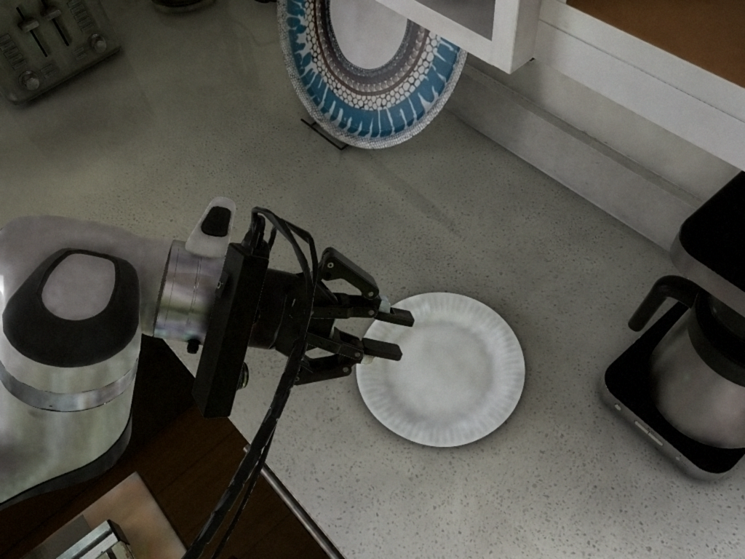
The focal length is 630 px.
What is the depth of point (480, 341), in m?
0.879
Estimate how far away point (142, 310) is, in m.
0.508
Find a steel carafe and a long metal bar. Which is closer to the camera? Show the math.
Steel carafe: pixel (714, 387), depth ~ 65.6 cm
Long metal bar: pixel (286, 498), depth ~ 85.7 cm
Compare the depths: 65.6 < 85.7
Closer to the camera: steel carafe
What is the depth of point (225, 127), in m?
1.174
